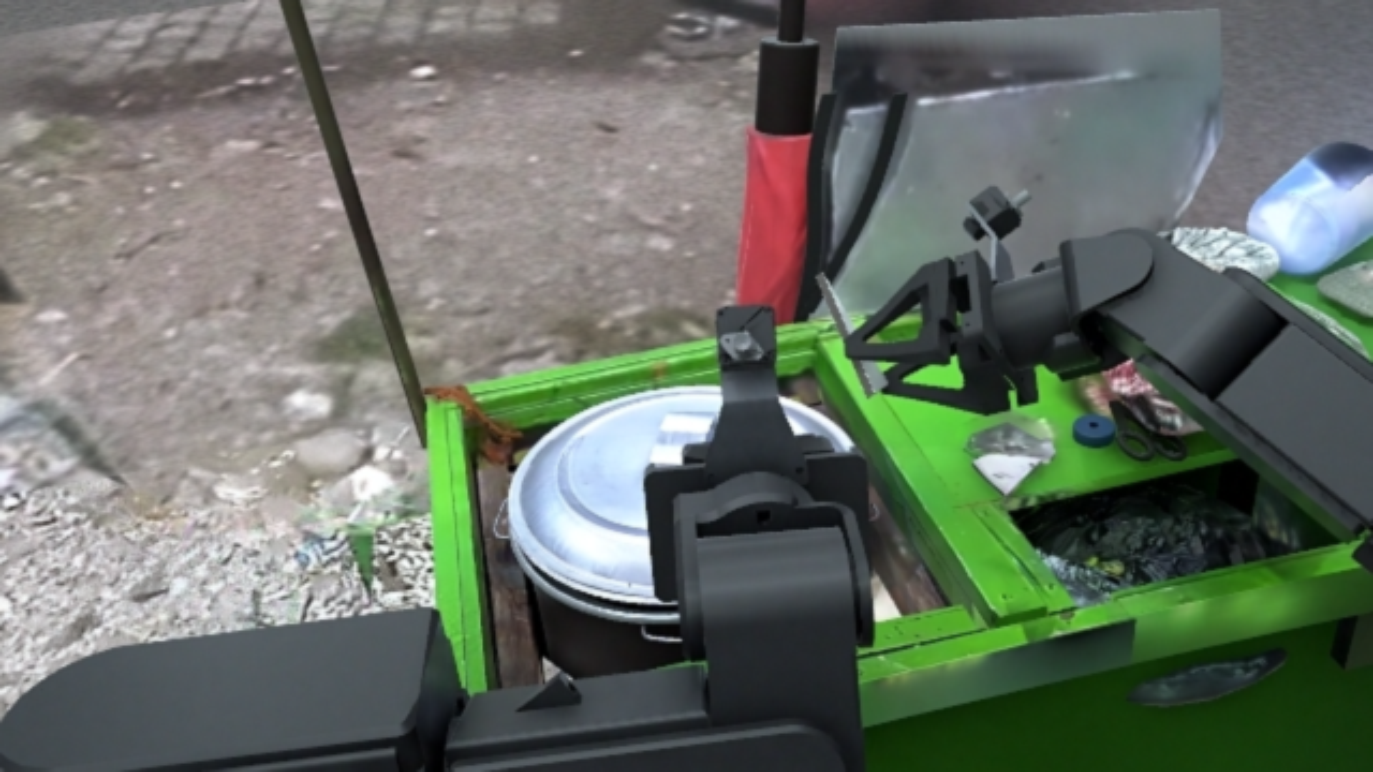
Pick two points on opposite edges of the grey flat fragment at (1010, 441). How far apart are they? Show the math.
True size ≈ 6.4 cm
Opposite edges: (967, 437), (1053, 445)
Size in the image = √((1053 - 967)² + (445 - 437)²) = 86 px
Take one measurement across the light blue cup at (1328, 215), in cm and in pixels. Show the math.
True size ≈ 8.9 cm
Opposite edges: (1291, 169), (1355, 247)
Size in the image = √((1355 - 1291)² + (247 - 169)²) = 101 px
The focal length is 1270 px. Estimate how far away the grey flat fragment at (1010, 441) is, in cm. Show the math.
Depth = focal length × true size / size in the image = 1270 × 6.4 / 86 = 94.5 cm
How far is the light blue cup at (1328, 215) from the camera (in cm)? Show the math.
Depth = focal length × true size / size in the image = 1270 × 8.9 / 101 = 111.9 cm
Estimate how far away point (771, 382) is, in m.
0.57
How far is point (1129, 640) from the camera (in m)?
0.82
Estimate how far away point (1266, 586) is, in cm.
82.8
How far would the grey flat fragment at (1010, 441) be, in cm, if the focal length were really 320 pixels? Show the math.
Depth = focal length × true size / size in the image = 320 × 6.4 / 86 = 23.8 cm
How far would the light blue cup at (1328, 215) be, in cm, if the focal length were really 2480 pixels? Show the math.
Depth = focal length × true size / size in the image = 2480 × 8.9 / 101 = 218.5 cm
